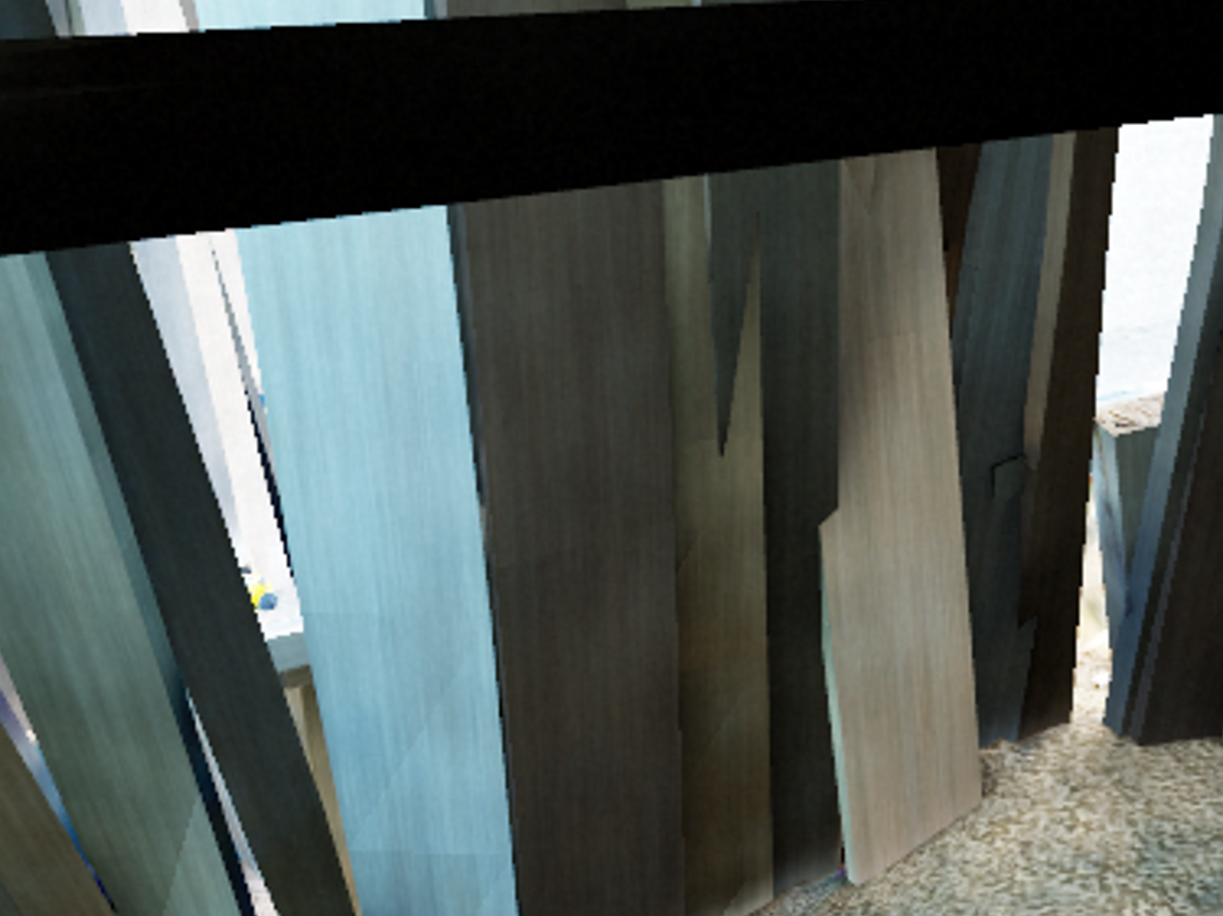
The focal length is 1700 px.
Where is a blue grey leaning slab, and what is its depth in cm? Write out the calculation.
Pixel: (415, 800)
Endpoints: (306, 642), (495, 620)
Size in pixels = sqrt((495 - 306)^2 + (642 - 620)^2) = 190 px
Real size: about 20.8 cm
Distance = focal length * real size / size in pixels = 1700 * 20.8 / 190 = 186.1 cm
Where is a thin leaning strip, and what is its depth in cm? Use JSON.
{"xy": [171, 454], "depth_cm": 152.9}
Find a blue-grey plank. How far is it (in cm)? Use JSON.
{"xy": [1120, 500], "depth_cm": 204.5}
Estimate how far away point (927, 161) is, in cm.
180.8
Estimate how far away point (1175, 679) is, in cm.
208.4
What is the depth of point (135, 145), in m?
0.675
